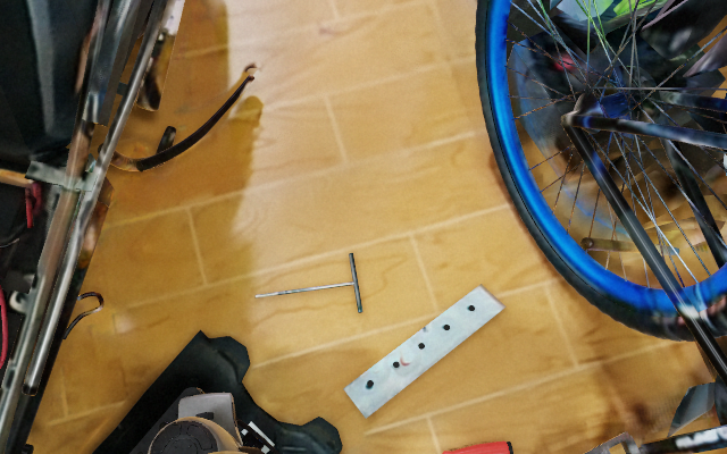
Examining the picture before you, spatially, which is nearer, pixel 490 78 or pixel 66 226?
pixel 66 226

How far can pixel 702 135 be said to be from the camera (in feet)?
2.677

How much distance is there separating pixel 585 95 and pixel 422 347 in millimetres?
468

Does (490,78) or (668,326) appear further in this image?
(490,78)

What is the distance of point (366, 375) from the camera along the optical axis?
47.15 inches

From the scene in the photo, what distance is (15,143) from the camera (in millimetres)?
935

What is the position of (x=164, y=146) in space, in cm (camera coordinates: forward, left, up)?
(131.0, 34.2, 13.7)

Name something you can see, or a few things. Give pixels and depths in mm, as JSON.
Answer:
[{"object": "white strip", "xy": [399, 377], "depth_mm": 1198}, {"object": "bicycle", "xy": [704, 314], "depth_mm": 932}]

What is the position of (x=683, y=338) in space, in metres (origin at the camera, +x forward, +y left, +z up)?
(0.988, -0.414, -0.145)

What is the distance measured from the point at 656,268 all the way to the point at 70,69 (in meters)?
0.756

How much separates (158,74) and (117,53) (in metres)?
0.285

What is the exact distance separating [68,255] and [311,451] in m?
0.473

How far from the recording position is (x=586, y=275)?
116.7 cm

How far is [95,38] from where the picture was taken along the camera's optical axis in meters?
0.911

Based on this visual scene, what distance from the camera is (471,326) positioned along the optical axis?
48.48 inches

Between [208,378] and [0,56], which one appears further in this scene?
[208,378]

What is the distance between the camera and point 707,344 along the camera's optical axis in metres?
0.924

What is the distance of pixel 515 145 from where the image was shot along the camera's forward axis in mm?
1263
